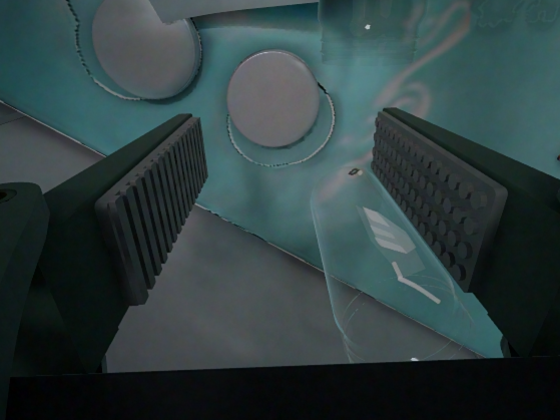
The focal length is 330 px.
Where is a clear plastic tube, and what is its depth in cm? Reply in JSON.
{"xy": [367, 260], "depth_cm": 12.3}
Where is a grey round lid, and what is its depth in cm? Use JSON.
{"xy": [282, 112], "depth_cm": 18.4}
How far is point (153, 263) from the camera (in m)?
0.067
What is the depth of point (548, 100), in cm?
19.4
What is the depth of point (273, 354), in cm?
16.0
